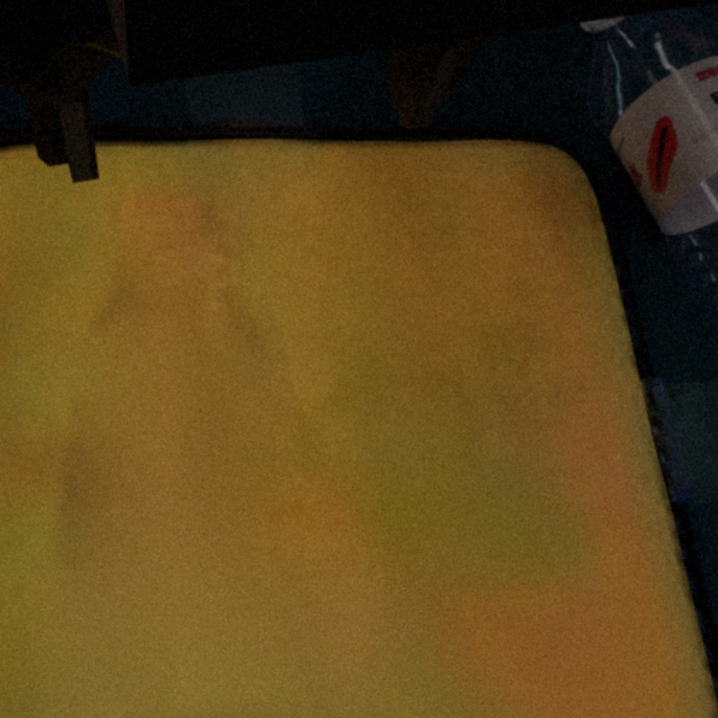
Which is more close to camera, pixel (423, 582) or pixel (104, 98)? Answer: Pixel (423, 582)
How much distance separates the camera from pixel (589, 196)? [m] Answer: 0.432 meters
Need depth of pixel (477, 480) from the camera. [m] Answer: 0.366 meters
